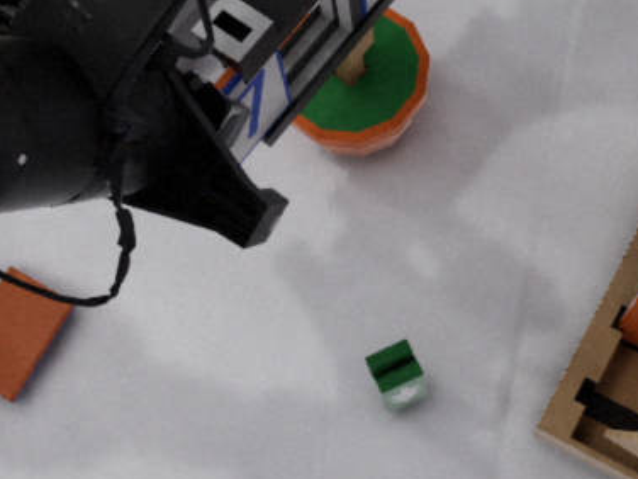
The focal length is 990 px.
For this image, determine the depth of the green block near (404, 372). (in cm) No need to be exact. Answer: 50
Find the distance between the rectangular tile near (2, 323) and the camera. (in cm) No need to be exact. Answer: 60
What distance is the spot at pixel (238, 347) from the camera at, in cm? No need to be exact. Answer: 58
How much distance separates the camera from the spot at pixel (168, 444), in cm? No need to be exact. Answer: 57
